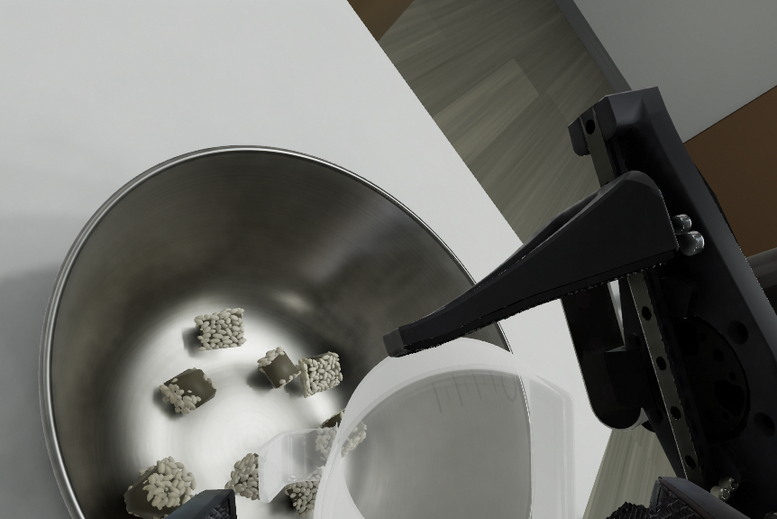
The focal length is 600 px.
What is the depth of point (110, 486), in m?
0.24
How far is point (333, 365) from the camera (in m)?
0.33
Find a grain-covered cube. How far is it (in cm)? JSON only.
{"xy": [318, 370], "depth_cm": 31.9}
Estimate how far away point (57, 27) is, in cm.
31.6
